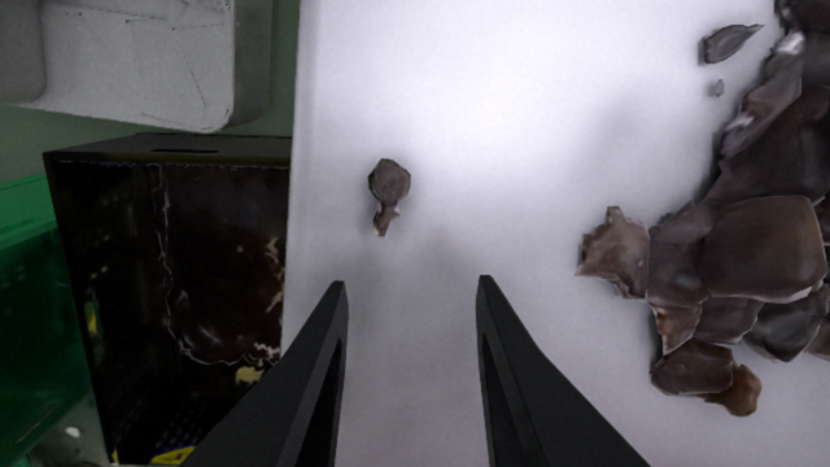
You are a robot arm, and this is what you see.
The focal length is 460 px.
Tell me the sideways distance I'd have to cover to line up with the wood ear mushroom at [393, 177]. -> 0.7 cm to the left.
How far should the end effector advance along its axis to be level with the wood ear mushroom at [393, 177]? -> 5.2 cm.
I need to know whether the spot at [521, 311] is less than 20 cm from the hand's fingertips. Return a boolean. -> True
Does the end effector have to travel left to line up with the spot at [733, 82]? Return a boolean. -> False
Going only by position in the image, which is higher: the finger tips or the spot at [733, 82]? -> The spot at [733, 82].
